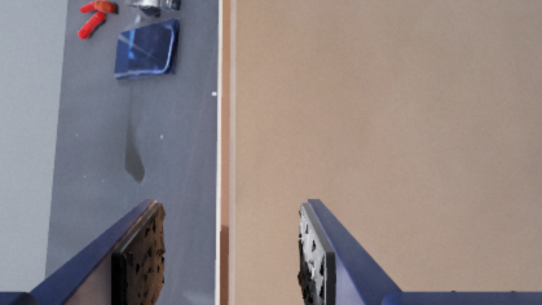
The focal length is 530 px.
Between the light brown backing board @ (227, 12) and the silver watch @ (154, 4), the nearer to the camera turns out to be the light brown backing board.
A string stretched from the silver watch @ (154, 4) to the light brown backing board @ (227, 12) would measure twenty inches.
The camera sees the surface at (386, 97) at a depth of fifteen inches.
